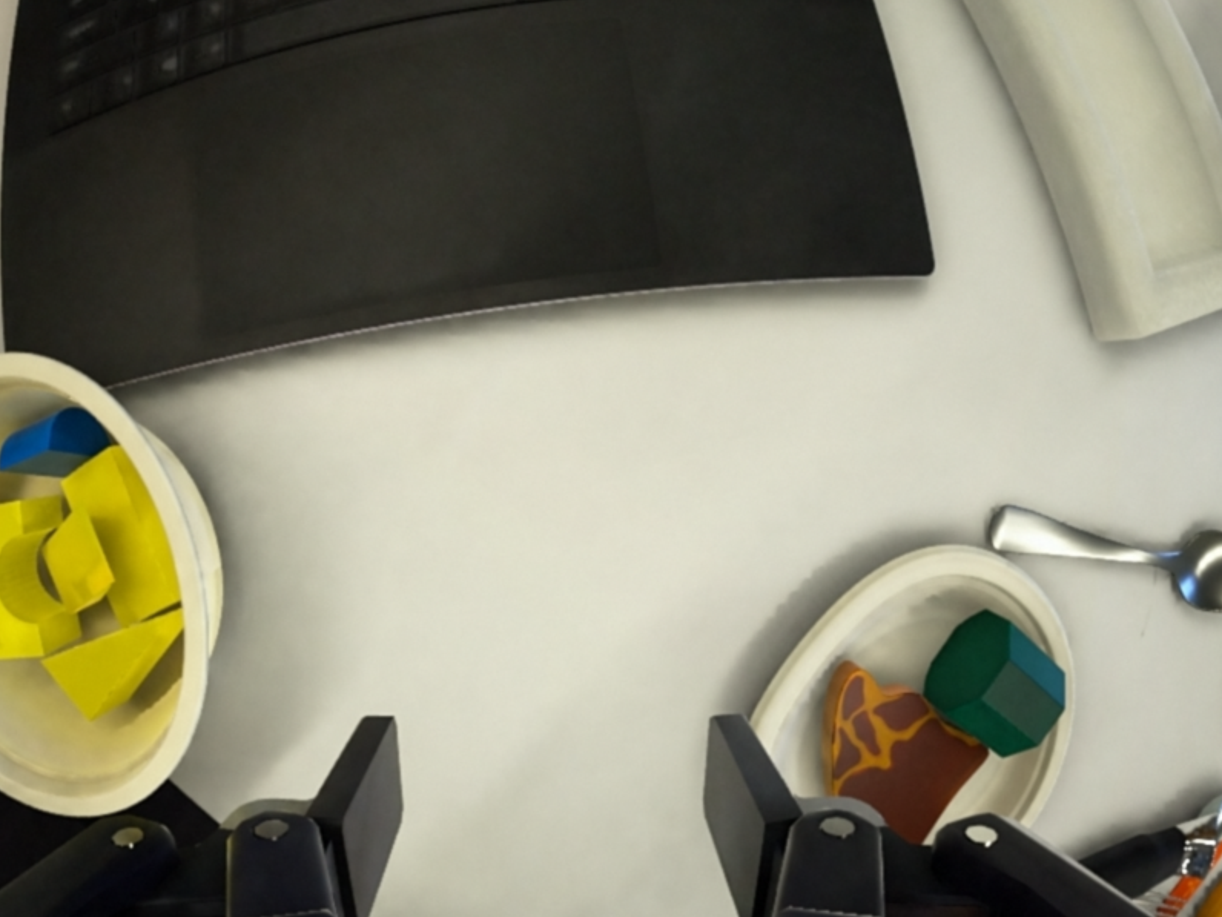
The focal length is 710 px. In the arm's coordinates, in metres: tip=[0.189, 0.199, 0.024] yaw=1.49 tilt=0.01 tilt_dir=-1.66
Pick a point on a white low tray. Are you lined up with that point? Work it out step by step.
White low tray: at (1142, 102)
Spot straight below the gripper: (555, 604)
Error right in the image ≈ 0.259 m
Error up in the image ≈ 0.218 m
Image right, in the arm's axes = (cos(yaw), sin(yaw)) = (cos(1.49), sin(1.49)) = (0.081, 0.997)
Image up, in the arm's axes = (-sin(yaw), cos(yaw)) = (-0.997, 0.081)
Move = error right · image right + error up · image up = 0.259 · (0.081, 0.997) + 0.218 · (-0.997, 0.081) = (-0.196, 0.276) m
Target = tip + move = (0.189, 0.199) + (-0.196, 0.276) = (-0.007, 0.475) m
Distance to move = √((-0.196)² + 0.276²) = 0.339 m
Lined up (within 0.02 m)? 0.339 ≥ 0.02, so no
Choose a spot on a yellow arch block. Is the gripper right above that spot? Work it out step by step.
Yellow arch block: at (2, 552)
Spot straight below the gripper: (555, 604)
Error right in the image ≈ -0.201 m
Error up in the image ≈ 0.023 m
Image right, in the arm's axes = (cos(yaw), sin(yaw)) = (cos(1.49), sin(1.49)) = (0.081, 0.997)
Image up, in the arm's axes = (-sin(yaw), cos(yaw)) = (-0.997, 0.081)
Move = error right · image right + error up · image up = -0.201 · (0.081, 0.997) + 0.023 · (-0.997, 0.081) = (-0.039, -0.199) m
Target = tip + move = (0.189, 0.199) + (-0.039, -0.199) = (0.150, 0.000) m
Distance to move = √((-0.039)² + (-0.199)²) = 0.203 m
Lined up (within 0.02 m)? 0.203 ≥ 0.02, so no
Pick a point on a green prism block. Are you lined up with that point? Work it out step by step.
Green prism block: at (1029, 698)
Spot straight below the gripper: (555, 604)
Error right in the image ≈ 0.165 m
Error up in the image ≈ -0.026 m
Image right, in the arm's axes = (cos(yaw), sin(yaw)) = (cos(1.49), sin(1.49)) = (0.081, 0.997)
Image up, in the arm's axes = (-sin(yaw), cos(yaw)) = (-0.997, 0.081)
Move = error right · image right + error up · image up = 0.165 · (0.081, 0.997) + (-0.026) · (-0.997, 0.081) = (0.039, 0.162) m
Target = tip + move = (0.189, 0.199) + (0.039, 0.162) = (0.228, 0.361) m
Distance to move = √(0.039² + 0.162²) = 0.167 m
Lined up (within 0.02 m)? 0.167 ≥ 0.02, so no
